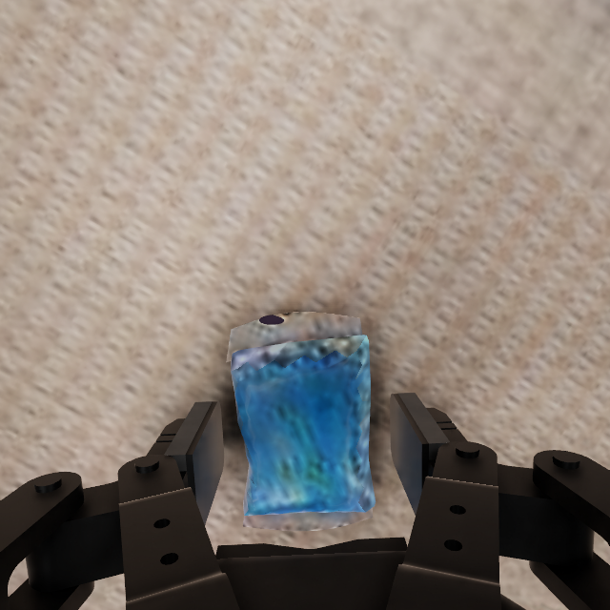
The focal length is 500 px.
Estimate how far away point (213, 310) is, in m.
0.153
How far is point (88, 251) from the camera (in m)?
0.149
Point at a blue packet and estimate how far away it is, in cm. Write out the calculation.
Pixel: (301, 413)
Edge pixels: (238, 423), (369, 418)
Span in pixels = √((369 − 238)² + (423 − 418)²) = 131 px
Actual span ≈ 3.9 cm
Depth = focal length × actual span / span in pixels = 500 × 3.9 / 131 = 14.9 cm
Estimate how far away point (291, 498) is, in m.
0.147
